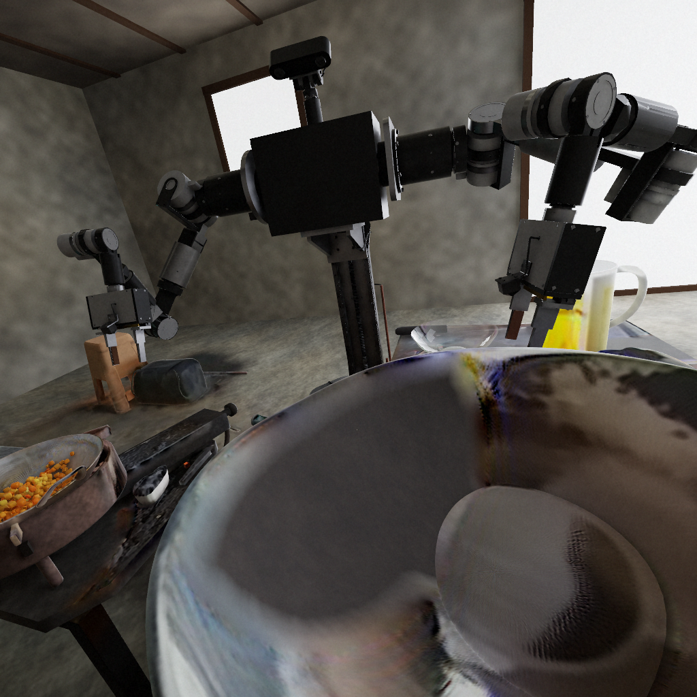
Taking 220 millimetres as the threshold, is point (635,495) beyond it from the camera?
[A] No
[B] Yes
B
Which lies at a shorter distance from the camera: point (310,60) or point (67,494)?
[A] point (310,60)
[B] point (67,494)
B
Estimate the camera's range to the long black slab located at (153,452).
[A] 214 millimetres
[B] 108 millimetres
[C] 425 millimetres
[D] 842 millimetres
D
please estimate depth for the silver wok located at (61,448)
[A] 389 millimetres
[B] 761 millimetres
B
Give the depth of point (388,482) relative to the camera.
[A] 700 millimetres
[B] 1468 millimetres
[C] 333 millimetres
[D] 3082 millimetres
C
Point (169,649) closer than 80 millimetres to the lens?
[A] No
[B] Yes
A
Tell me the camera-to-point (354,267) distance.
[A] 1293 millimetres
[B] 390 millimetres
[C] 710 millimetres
A
